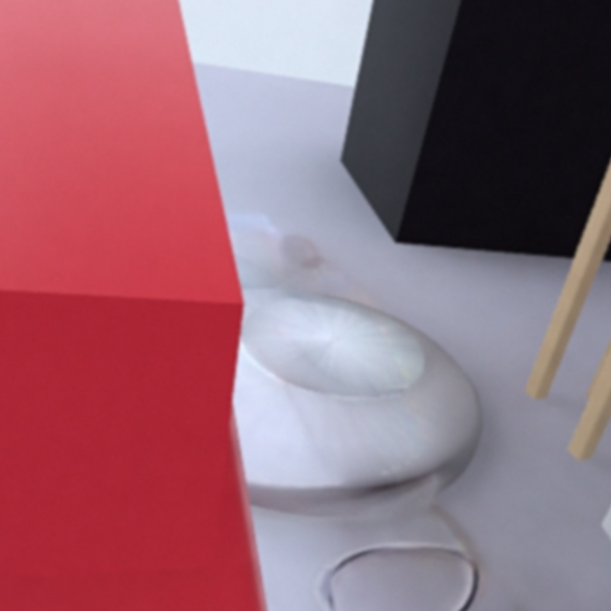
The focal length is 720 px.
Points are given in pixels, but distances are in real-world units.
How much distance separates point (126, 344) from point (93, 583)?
0.155ft

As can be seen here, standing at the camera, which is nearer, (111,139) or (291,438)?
(111,139)

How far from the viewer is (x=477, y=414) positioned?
0.87 m

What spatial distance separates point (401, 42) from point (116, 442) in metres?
1.45

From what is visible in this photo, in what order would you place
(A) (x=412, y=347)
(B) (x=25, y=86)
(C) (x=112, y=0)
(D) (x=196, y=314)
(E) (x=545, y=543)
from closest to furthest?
1. (D) (x=196, y=314)
2. (B) (x=25, y=86)
3. (C) (x=112, y=0)
4. (E) (x=545, y=543)
5. (A) (x=412, y=347)

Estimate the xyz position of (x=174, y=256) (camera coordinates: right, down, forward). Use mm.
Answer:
(-18, -7, 104)

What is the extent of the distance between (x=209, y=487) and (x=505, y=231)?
1395mm

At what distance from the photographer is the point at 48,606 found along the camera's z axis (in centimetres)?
11.8

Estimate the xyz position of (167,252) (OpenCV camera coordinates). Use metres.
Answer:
(-0.020, -0.007, 0.105)

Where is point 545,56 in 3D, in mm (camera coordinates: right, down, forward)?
(412, -423, 1242)

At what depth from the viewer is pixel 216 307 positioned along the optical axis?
0.10 metres

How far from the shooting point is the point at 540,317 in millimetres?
1213

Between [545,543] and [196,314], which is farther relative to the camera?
[545,543]

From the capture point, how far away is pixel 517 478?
814 millimetres

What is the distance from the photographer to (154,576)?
118 millimetres

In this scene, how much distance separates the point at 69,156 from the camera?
133mm

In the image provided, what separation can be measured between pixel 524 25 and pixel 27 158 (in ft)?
4.05

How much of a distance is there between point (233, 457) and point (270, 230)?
1.26m

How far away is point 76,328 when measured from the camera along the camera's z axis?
93 mm

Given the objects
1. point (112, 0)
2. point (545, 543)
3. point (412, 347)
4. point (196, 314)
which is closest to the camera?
point (196, 314)

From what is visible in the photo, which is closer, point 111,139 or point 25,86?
point 111,139

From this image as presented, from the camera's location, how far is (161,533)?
0.368ft

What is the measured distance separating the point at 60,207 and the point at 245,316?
859 millimetres
